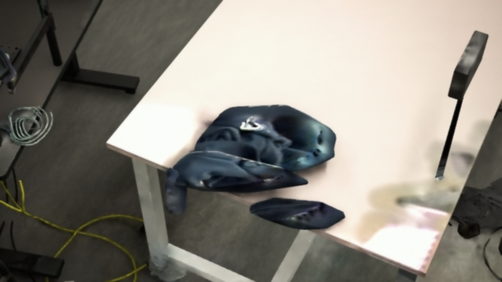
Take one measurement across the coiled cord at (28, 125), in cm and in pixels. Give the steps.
True size ≈ 12.4 cm
Edge pixels: (9, 127), (52, 124)
Apparent size = √((52 - 9)² + (127 - 124)²) = 43 px
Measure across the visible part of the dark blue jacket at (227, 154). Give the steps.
True size ≈ 46.9 cm
Edge pixels: (166, 169), (332, 130)
Apparent size = √((332 - 166)² + (169 - 130)²) = 171 px
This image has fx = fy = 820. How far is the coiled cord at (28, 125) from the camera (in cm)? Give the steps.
Depth = focal length · true size / apparent size = 820 · 12.4 / 43 = 236.5 cm
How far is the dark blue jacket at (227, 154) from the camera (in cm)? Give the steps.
Depth = focal length · true size / apparent size = 820 · 46.9 / 171 = 224.9 cm
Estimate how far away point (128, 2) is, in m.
3.967
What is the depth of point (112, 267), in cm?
299.4
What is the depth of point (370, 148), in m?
2.316
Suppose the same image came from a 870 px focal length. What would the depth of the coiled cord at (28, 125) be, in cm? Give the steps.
Depth = focal length · true size / apparent size = 870 · 12.4 / 43 = 250.9 cm
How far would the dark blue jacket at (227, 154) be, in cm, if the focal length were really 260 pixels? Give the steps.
Depth = focal length · true size / apparent size = 260 · 46.9 / 171 = 71.3 cm
